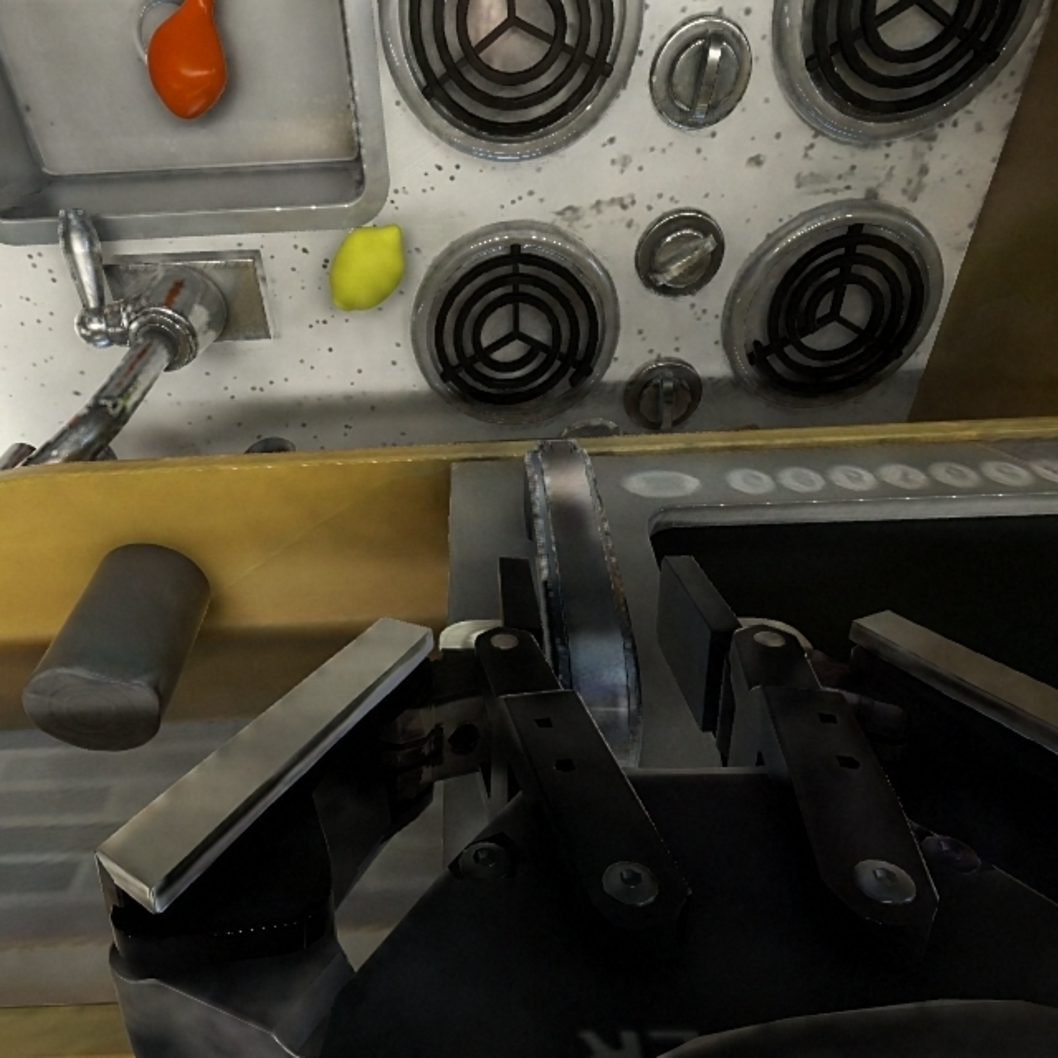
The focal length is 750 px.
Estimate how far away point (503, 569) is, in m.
0.159
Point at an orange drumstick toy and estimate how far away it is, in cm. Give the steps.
Location: (189, 43)
Opposite edges: (147, 67), (222, 53)
Span in pixels = √((222 - 147)² + (67 - 53)²) = 76 px
Real span ≈ 4.5 cm
Distance from the camera = focal length · real span / span in pixels = 750 · 4.5 / 76 = 44.4 cm
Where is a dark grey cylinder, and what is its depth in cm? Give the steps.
Location: (138, 633)
Opposite edges: (70, 743), (184, 555)
Span in pixels = √((184 - 70)² + (743 - 555)²) = 220 px
Real span ≈ 7.2 cm
Distance from the camera = focal length · real span / span in pixels = 750 · 7.2 / 220 = 24.5 cm
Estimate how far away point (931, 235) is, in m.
0.451
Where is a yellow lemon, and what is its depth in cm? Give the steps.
Location: (367, 275)
Opposite edges: (364, 226), (369, 308)
Span in pixels = √((369 - 364)² + (308 - 226)²) = 82 px
Real span ≈ 4.5 cm
Distance from the camera = focal length · real span / span in pixels = 750 · 4.5 / 82 = 41.2 cm
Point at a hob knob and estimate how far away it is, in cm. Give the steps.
Location: (696, 80)
Opposite edges: (684, 46), (724, 100)
Span in pixels = √((724 - 684)² + (100 - 46)²) = 67 px
Real span ≈ 3.5 cm
Distance from the camera = focal length · real span / span in pixels = 750 · 3.5 / 67 = 39.2 cm
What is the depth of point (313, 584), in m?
0.293
